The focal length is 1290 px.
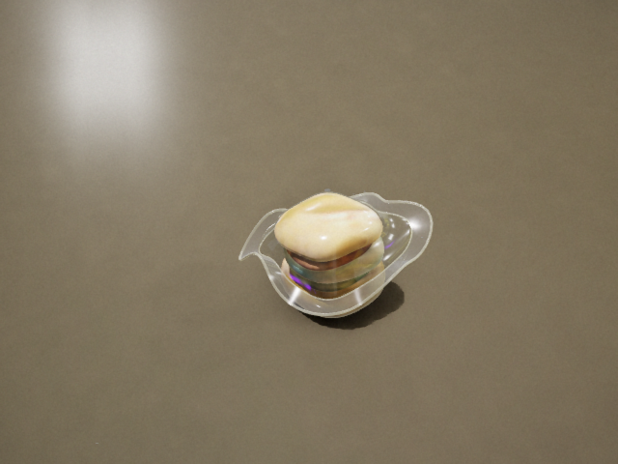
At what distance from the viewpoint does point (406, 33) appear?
42.8 cm

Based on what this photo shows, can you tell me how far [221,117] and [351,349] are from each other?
10.4 centimetres

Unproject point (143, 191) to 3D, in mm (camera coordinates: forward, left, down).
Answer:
(369, 47, -11)

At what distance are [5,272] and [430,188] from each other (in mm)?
120

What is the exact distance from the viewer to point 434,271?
0.343m

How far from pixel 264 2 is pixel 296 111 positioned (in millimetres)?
64

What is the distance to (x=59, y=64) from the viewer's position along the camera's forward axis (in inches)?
16.45

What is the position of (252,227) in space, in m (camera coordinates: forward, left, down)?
(0.357, 0.016, -0.001)

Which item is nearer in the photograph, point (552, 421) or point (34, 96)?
point (552, 421)

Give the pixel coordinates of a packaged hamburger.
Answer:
(312, 256)

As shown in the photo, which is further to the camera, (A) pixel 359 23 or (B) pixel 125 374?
(A) pixel 359 23

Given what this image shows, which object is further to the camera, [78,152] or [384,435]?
[78,152]

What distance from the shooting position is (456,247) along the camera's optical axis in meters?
0.349

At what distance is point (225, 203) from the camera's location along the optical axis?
36.5 centimetres

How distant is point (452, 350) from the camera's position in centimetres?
32.1

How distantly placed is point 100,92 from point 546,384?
0.571 ft

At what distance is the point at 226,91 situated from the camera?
405 millimetres

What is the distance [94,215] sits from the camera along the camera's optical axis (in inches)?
14.26
